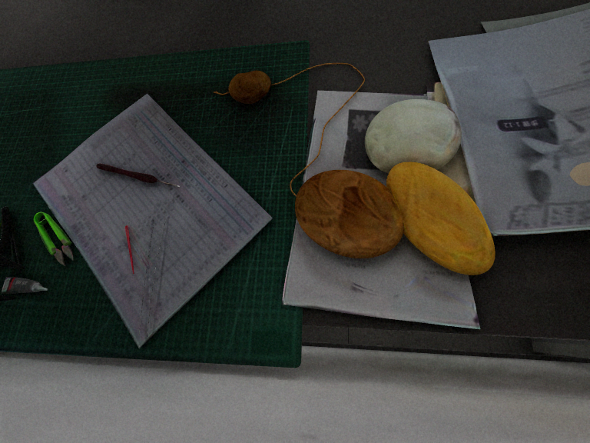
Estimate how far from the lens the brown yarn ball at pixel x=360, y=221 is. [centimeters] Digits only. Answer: 33.0
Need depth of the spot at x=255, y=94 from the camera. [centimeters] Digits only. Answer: 44.6
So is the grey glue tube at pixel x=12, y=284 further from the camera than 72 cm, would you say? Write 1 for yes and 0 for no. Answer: 0
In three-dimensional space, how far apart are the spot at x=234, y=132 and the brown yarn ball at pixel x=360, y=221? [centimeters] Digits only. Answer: 22.9
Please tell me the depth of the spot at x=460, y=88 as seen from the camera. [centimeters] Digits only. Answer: 40.5
